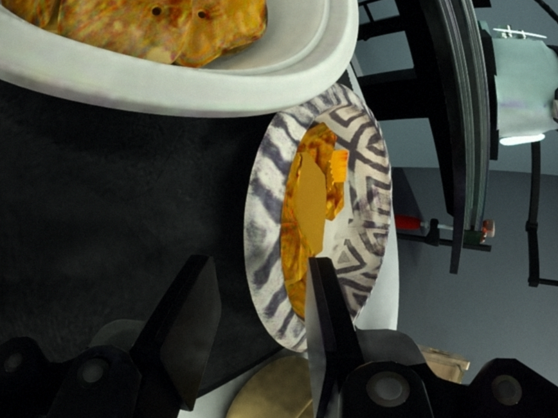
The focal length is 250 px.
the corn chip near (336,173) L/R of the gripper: right
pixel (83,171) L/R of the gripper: left
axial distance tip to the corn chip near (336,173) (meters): 0.11
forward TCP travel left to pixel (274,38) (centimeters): 4
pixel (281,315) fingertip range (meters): 0.03
